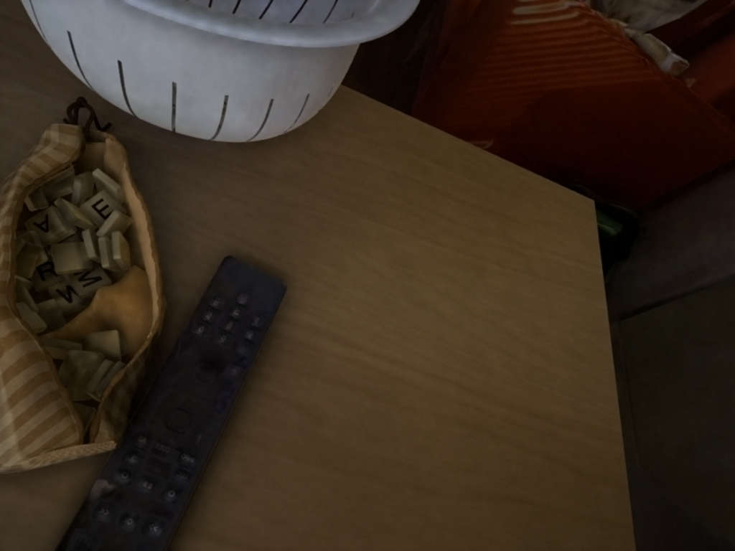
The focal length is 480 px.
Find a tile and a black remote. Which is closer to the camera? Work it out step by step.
Tile: at (117, 243), depth ≈ 28.8 cm
Black remote: at (182, 408), depth ≈ 26.0 cm
Comparison: 26.0 < 28.8
Answer: black remote
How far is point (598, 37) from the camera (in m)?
0.985
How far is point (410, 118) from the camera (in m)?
0.479
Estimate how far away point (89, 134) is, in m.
0.290
